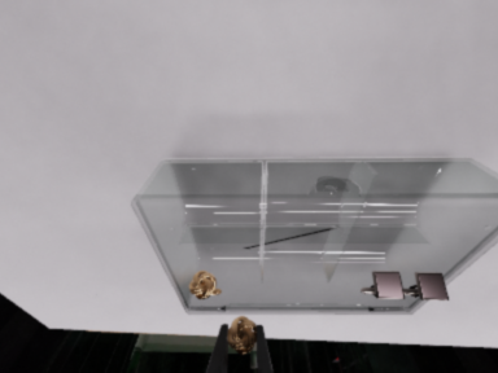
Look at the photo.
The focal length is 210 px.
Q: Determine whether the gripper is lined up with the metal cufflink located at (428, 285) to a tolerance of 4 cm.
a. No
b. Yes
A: a. No
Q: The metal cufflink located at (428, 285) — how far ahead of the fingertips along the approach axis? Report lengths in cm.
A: 1.8 cm
